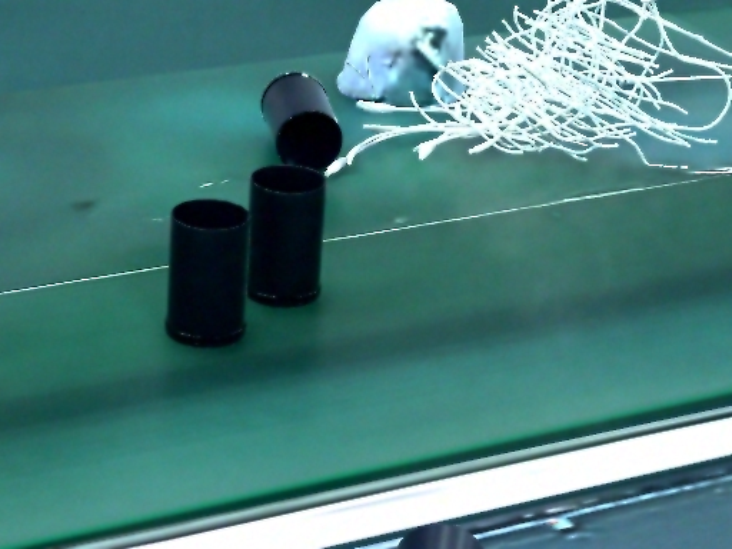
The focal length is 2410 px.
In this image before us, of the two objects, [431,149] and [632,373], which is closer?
[632,373]

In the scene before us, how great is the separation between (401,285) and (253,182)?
164 millimetres

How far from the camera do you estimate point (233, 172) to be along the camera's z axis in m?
2.17

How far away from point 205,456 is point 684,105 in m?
0.89

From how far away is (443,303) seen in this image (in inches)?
76.72

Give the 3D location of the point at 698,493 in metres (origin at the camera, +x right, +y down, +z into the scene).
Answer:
(0.233, 0.154, 1.691)

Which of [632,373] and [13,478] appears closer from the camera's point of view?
[13,478]

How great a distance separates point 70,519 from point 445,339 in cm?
40.3

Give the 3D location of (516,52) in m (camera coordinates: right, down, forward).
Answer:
(0.138, -0.203, 2.205)

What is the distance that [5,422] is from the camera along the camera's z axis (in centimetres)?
171.7

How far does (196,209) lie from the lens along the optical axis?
185.7cm

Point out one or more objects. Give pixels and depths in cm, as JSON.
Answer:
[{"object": "white rail", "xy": [664, 441], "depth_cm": 174.6}, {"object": "black cylinder", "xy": [292, 239], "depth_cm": 189.4}]

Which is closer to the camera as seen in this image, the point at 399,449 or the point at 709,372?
the point at 399,449

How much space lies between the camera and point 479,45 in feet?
8.34

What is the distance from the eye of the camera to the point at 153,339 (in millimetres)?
1854

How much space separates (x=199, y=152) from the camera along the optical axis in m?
2.21

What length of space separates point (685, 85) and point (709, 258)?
1.445 feet

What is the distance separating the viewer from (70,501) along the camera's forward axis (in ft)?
5.32
